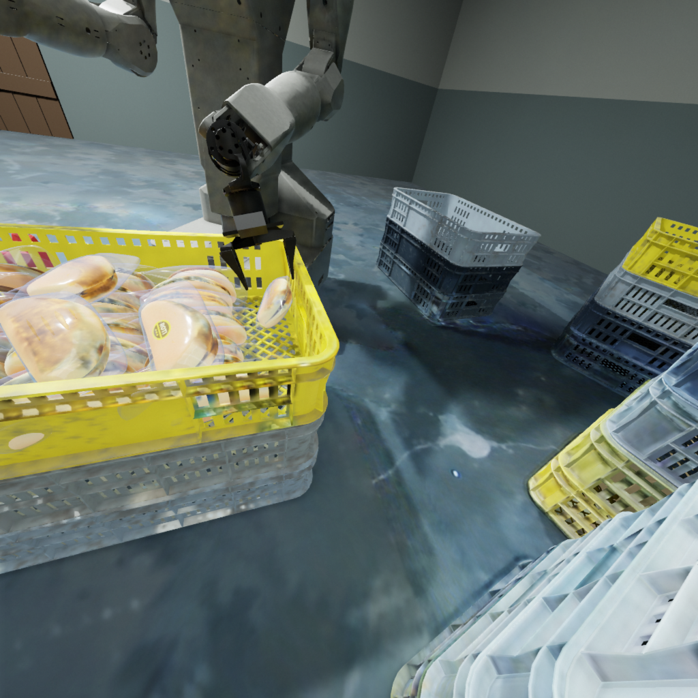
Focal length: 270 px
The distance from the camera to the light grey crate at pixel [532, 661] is 229 millimetres.
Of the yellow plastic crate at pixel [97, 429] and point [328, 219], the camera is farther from point [328, 219].
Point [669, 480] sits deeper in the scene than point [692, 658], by 335 millimetres.
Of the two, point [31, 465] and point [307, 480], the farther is point [307, 480].
